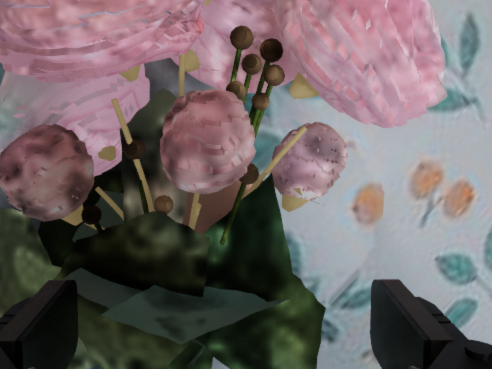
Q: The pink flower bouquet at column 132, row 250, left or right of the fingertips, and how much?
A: Around 0.029 m to the left.
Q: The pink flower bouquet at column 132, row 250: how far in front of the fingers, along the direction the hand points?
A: Close to 0.006 m.
